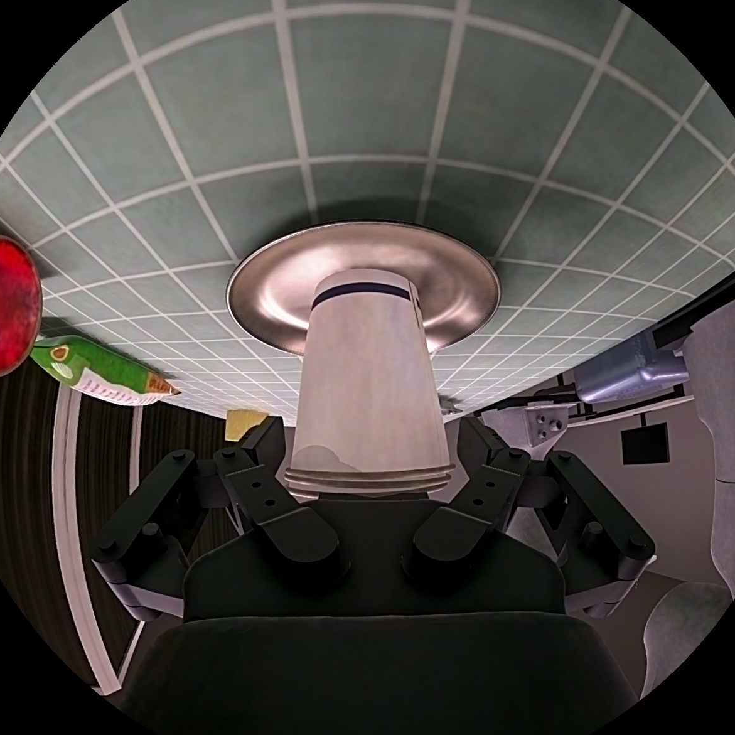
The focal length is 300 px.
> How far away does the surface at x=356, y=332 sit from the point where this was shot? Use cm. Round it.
12 cm
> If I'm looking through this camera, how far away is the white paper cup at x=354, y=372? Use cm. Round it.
11 cm
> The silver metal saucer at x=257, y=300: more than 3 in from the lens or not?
yes
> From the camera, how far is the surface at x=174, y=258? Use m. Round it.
0.11 m
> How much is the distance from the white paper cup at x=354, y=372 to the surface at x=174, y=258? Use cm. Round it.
10 cm
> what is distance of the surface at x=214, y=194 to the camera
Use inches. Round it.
3 in
